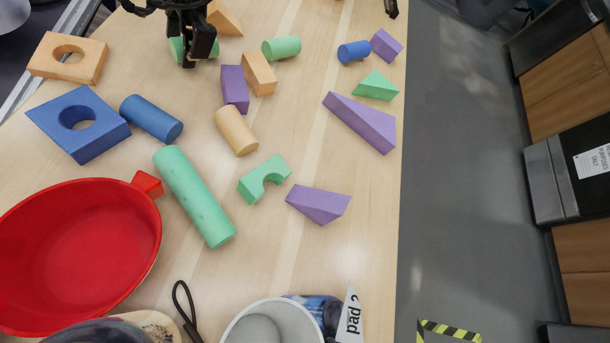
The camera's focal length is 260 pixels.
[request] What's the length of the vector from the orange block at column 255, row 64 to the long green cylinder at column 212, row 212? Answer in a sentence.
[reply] A straight line from the orange block at column 255, row 64 to the long green cylinder at column 212, row 212 would be 277 mm long.
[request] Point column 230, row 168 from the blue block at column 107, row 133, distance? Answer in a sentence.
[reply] The distance of point column 230, row 168 from the blue block at column 107, row 133 is about 163 mm.
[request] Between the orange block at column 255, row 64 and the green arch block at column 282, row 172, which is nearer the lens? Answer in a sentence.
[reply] Comparing how far the green arch block at column 282, row 172 and the orange block at column 255, row 64 are from the camera, the nearer is the green arch block.
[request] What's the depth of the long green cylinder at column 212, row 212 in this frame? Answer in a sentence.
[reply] From the lens, the long green cylinder at column 212, row 212 is about 342 mm away.
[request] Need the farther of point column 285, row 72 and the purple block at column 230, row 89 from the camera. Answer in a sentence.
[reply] Of point column 285, row 72 and the purple block at column 230, row 89, the more remote from the camera is point column 285, row 72.
